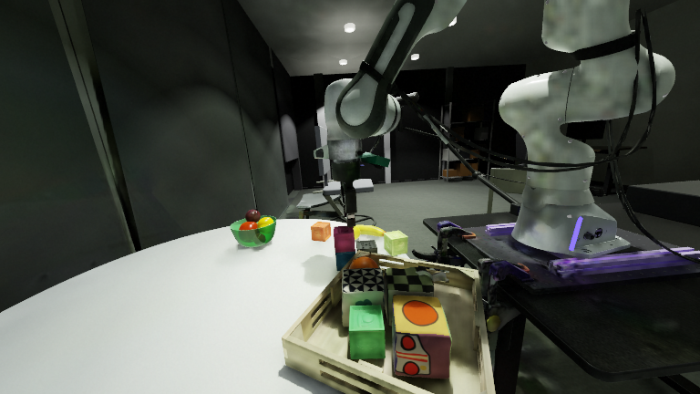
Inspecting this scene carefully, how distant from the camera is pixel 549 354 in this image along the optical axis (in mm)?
1096

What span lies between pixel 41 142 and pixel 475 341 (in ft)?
4.275

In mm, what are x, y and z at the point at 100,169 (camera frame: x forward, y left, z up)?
(887, 991, 111)

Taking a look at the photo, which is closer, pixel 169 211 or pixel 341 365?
pixel 341 365

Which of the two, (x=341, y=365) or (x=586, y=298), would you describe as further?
(x=586, y=298)

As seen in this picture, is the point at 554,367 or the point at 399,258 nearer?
the point at 399,258

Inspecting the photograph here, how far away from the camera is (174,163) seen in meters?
1.267

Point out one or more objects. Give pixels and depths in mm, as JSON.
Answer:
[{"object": "yellow picture cube", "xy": [423, 354], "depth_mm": 301}, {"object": "lime green block", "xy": [392, 240], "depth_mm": 650}, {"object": "green bowl", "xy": [258, 235], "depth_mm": 729}]

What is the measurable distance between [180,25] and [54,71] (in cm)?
93.8

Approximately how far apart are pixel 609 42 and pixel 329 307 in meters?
0.688

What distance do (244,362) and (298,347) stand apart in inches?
4.39

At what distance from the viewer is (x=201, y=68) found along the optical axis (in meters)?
1.629

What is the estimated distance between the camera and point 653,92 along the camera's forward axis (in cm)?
36.9

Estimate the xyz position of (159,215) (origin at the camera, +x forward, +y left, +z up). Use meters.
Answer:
(1.126, 0.964, -0.094)

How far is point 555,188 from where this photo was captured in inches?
19.10

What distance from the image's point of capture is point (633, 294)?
0.415 meters

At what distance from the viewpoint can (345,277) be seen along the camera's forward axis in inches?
16.70

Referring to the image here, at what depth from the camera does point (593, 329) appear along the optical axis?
0.347 m
